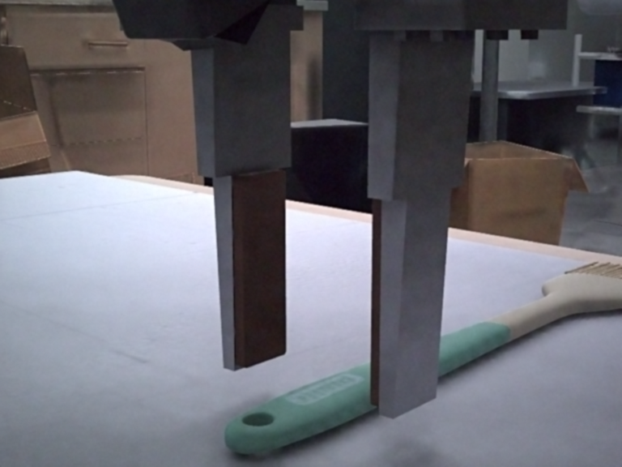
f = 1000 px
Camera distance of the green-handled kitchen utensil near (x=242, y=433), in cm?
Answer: 21.1cm.
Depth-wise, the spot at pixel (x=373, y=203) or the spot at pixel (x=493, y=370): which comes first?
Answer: The spot at pixel (x=373, y=203).
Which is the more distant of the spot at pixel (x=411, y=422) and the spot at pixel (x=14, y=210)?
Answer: The spot at pixel (x=14, y=210).
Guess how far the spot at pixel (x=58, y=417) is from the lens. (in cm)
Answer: 23.6cm.
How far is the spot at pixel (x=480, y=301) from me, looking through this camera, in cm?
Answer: 33.8cm.
